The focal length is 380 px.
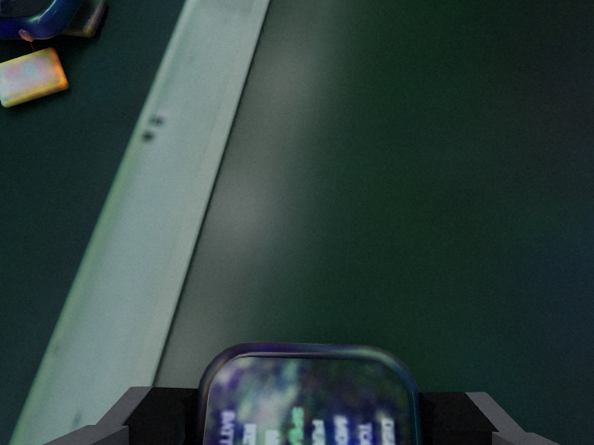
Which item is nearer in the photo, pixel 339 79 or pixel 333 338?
pixel 333 338

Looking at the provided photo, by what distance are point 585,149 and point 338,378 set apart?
16.7cm

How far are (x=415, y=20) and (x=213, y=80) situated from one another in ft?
0.36

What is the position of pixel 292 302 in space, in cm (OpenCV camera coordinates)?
(-0.2, 3.2, 15.1)

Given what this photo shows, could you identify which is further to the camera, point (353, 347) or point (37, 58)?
point (37, 58)

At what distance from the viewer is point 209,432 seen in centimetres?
8.0

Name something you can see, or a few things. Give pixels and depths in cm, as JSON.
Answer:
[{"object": "side rail", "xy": [110, 307], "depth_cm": 14.7}]

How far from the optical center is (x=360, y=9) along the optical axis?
0.20 metres

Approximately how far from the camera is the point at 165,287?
0.490 ft

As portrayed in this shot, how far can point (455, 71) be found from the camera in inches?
7.37

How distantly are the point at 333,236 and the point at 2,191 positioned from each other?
0.486 feet

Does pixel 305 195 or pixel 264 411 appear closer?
pixel 264 411

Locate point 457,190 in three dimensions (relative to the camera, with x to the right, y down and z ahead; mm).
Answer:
(71, -14, 167)

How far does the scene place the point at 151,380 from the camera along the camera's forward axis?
139 mm

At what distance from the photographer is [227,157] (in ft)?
0.56

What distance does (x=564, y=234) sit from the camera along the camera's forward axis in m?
0.16

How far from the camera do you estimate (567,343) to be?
0.15m
